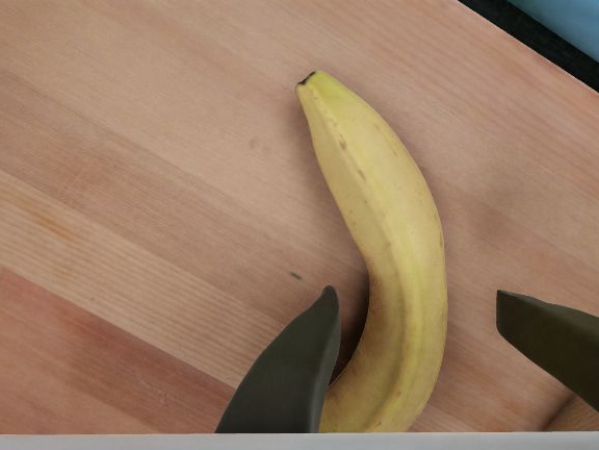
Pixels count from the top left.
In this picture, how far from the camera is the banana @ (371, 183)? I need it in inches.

5.0

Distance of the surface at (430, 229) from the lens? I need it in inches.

5.1

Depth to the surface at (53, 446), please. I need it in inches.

2.1

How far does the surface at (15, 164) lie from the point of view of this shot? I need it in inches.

7.1

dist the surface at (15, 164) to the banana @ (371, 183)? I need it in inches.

6.8

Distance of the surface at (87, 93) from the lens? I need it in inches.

6.7

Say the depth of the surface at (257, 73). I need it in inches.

6.3

